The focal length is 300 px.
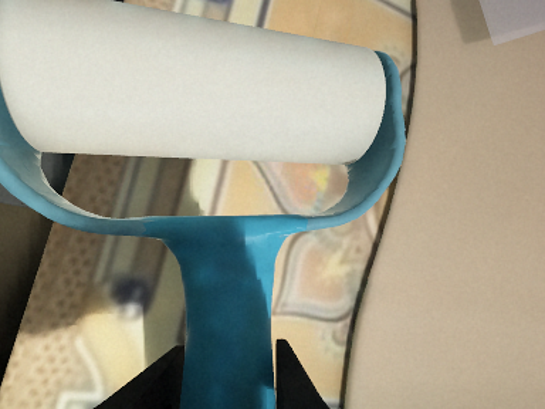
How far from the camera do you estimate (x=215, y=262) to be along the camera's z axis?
70 millimetres

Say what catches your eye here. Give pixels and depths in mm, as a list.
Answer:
- blue lint roller [151,105]: 71 mm

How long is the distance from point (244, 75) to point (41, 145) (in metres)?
0.053

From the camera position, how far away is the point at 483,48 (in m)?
0.216

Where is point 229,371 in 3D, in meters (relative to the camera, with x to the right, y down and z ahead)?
(-0.010, 0.038, 0.068)

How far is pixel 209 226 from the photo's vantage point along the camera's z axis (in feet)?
0.233

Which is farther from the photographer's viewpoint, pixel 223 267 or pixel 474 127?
pixel 474 127

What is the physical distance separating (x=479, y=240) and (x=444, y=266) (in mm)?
34

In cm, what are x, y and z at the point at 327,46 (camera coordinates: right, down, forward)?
(1.6, -4.6, 8.6)

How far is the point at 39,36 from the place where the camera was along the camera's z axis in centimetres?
6.2

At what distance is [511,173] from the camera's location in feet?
0.718

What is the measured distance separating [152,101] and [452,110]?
0.674ft

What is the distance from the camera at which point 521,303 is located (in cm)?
21.5

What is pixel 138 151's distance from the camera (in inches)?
3.21

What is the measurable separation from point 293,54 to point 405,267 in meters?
0.154

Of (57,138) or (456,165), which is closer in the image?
(57,138)

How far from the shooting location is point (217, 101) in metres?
0.075

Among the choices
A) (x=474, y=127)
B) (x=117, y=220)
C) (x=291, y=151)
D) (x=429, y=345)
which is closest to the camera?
(x=117, y=220)
